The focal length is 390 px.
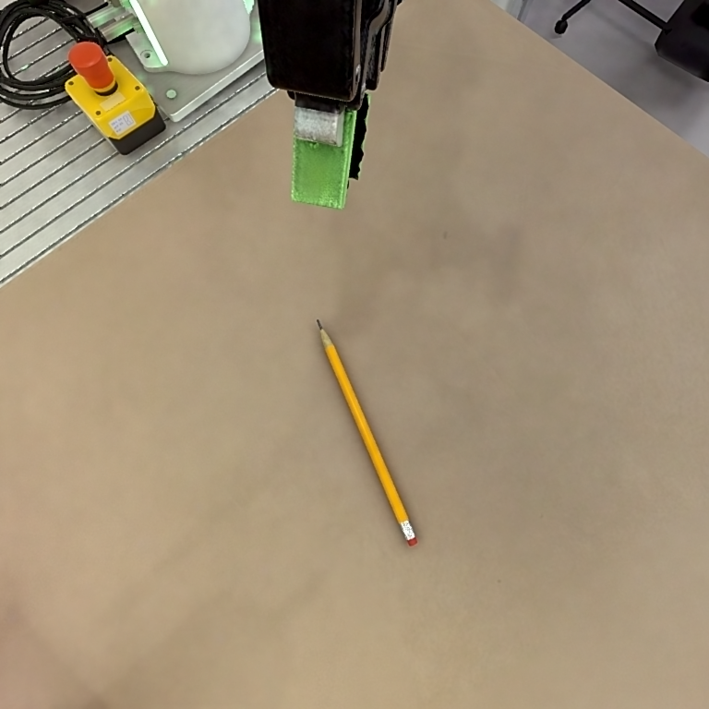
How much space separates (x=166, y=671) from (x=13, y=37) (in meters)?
0.84

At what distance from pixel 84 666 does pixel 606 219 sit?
528 mm

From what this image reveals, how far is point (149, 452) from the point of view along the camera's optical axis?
0.974 feet

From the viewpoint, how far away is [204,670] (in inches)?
10.28

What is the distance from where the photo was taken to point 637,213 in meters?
0.35

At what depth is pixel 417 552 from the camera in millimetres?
279

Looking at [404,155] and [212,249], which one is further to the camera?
[404,155]

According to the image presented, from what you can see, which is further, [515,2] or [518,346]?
[515,2]

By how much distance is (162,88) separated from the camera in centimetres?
53.1

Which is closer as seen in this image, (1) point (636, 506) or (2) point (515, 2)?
(1) point (636, 506)

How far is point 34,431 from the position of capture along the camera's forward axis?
0.30m

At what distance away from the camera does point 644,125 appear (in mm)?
373

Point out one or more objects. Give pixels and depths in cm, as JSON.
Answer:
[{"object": "yellow pencil", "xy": [379, 470], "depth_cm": 28.7}, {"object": "emergency stop button", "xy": [101, 87], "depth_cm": 46.1}]

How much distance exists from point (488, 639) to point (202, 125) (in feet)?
2.13

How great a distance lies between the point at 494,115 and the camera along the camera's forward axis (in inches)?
14.82

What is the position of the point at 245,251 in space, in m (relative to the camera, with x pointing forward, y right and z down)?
(0.340, -0.095, -0.089)

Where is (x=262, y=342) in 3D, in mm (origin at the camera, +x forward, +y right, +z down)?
(319, -75, -10)

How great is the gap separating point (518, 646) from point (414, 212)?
340 mm
